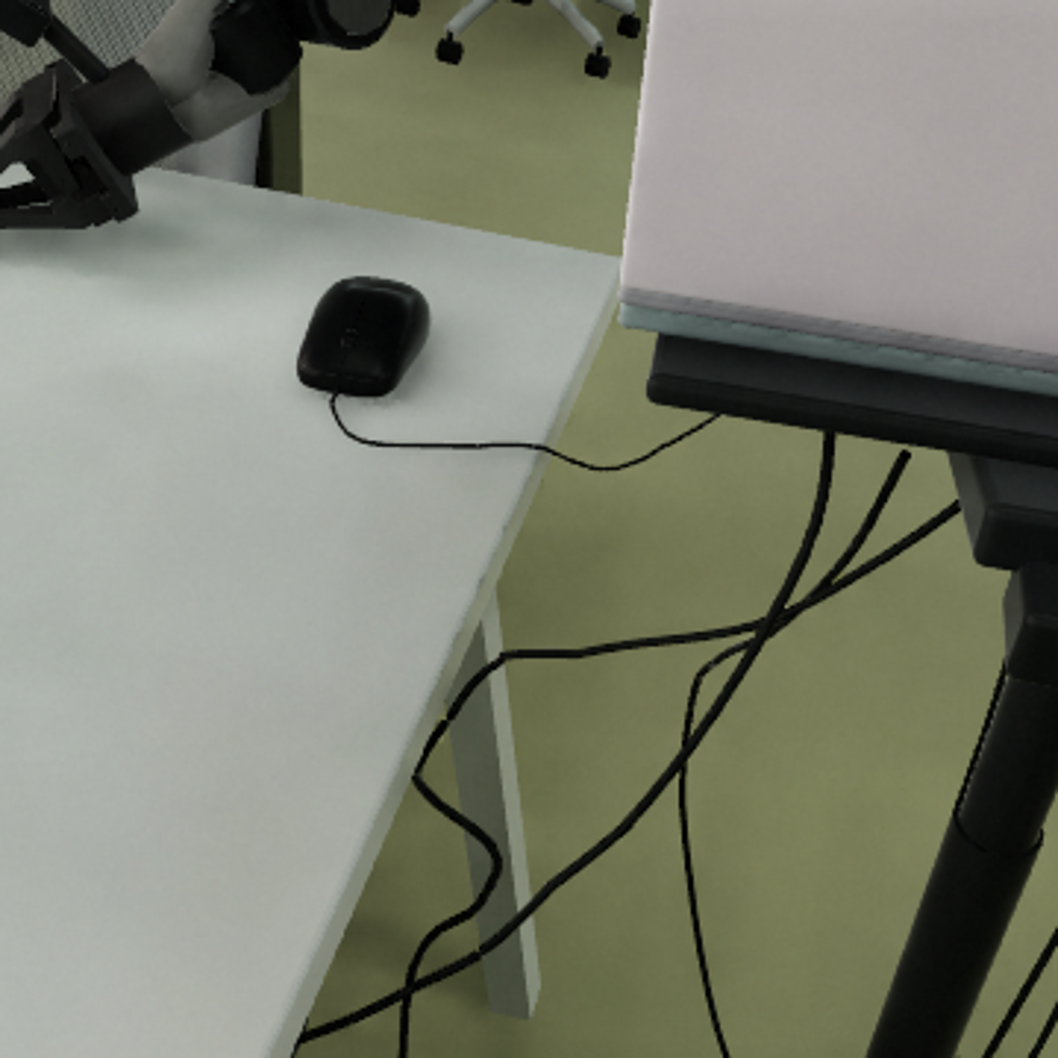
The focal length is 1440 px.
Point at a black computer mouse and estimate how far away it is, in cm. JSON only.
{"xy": [395, 318], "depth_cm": 79.4}
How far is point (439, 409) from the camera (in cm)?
78.2
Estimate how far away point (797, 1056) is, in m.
1.34
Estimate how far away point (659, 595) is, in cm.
187.3
